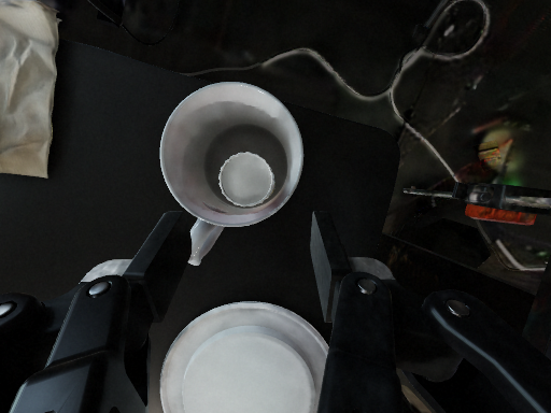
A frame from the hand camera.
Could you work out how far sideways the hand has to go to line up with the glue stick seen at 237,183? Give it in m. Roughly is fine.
Left: 0.01 m.
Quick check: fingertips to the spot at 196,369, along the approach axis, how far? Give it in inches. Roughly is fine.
Around 2 in.
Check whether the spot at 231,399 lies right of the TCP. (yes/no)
No.
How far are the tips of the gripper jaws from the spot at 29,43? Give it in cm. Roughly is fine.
Around 31 cm.
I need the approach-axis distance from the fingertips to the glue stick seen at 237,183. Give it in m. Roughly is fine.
Around 0.03 m.
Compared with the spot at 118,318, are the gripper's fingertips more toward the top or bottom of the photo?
Top.
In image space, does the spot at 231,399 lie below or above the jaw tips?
Below.
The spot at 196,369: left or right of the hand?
Left.
